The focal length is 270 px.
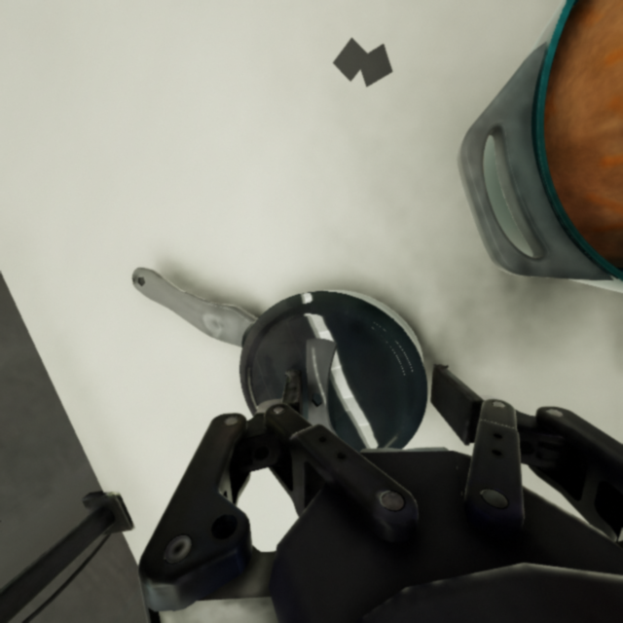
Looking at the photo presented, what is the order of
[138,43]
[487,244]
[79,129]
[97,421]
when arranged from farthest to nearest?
[97,421]
[79,129]
[138,43]
[487,244]

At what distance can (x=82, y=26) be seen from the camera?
0.19m

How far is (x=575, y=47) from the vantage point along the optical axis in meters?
0.07

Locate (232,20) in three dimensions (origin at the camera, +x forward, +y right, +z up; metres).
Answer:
(0.161, -0.047, 0.171)

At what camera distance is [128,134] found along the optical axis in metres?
0.20

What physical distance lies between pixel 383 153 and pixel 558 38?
9.3 cm

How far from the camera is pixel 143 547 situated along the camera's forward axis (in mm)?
294

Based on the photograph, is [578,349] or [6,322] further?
[6,322]

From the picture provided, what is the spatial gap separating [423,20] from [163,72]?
15.9 cm

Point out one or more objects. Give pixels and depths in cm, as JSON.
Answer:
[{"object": "teal pot", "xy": [513, 204], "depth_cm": 7.9}, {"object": "small frying pan", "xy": [236, 320], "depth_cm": 18.0}]

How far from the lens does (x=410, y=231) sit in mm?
160

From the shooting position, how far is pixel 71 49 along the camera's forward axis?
19.2cm

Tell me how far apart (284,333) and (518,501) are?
0.383 feet

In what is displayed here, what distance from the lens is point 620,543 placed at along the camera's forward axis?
68mm

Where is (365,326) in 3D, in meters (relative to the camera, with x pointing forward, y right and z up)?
(0.144, 0.029, -0.008)

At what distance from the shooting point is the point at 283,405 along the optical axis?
116mm

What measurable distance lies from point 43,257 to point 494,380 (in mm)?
368

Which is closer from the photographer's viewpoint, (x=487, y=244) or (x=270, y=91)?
(x=487, y=244)
